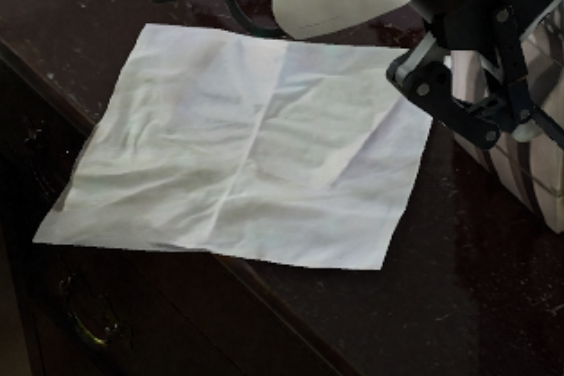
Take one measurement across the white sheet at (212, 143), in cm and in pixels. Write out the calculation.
Physical size ≈ 20.9 cm
Edge pixels: (91, 132), (419, 162)
Size in the image = √((419 − 91)² + (162 − 132)²) = 329 px
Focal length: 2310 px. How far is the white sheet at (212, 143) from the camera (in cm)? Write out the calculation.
Depth = focal length × physical size ÷ size in the image = 2310 × 20.9 ÷ 329 = 146.7 cm
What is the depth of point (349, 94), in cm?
149.8
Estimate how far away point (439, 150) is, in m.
1.461
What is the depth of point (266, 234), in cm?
139.3
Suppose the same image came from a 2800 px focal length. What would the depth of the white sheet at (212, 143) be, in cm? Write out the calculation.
Depth = focal length × physical size ÷ size in the image = 2800 × 20.9 ÷ 329 = 177.9 cm
